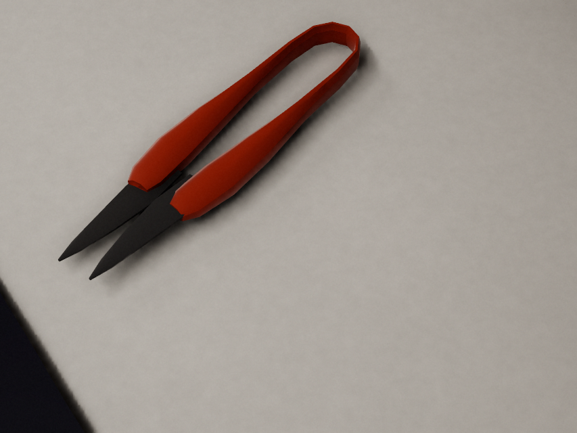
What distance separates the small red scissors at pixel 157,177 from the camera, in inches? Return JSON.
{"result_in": 14.5}
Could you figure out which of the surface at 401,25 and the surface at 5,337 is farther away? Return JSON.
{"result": "surface at 401,25"}
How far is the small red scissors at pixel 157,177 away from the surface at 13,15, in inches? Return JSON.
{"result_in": 3.2}
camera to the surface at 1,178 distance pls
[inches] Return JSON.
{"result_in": 14.9}
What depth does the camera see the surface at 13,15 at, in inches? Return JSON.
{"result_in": 16.4}
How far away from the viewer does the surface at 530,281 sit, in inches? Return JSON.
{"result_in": 14.0}
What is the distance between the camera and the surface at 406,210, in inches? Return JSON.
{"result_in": 14.5}
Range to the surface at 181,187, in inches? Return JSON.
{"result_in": 14.4}
